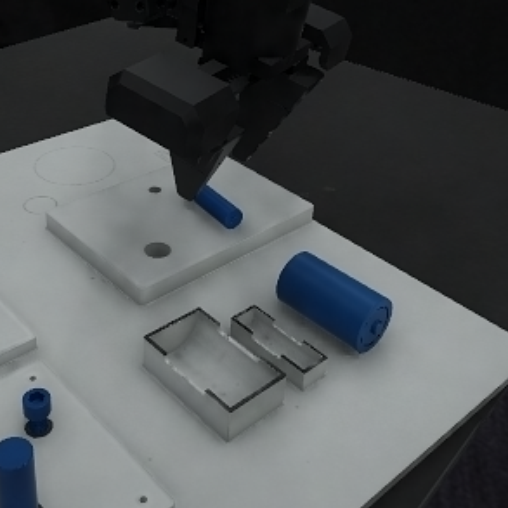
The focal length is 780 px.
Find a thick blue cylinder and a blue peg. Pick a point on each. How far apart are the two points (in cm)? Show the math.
Thick blue cylinder: pixel (359, 314), depth ~ 41.1 cm
Blue peg: pixel (19, 479), depth ~ 29.4 cm
Difference in the image plane ~ 15.8 cm
Depth difference = 41.1 - 29.4 = 11.7 cm
Straight-line distance = sqrt(difference in the image plane**2 + depth difference**2) = sqrt(15.8**2 + 11.7**2) = 19.7 cm
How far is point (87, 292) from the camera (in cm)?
46.3
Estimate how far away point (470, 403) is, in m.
0.397
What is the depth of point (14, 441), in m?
0.301
